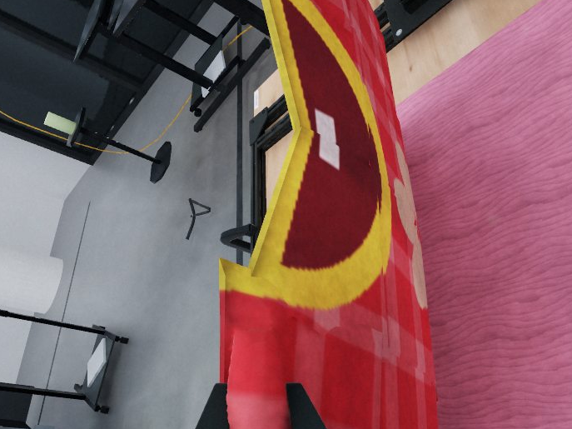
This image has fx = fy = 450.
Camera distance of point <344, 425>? Somewhere near 14 cm.
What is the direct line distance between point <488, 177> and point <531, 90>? 7 cm or so.
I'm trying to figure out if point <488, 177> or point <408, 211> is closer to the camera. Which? Point <408, 211> is the nearer one.
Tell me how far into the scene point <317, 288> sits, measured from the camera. About 15 cm from the camera.
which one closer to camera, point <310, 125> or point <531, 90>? Going with point <310, 125>.
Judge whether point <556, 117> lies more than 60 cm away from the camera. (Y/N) N
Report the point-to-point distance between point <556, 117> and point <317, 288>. Roughly 27 cm.
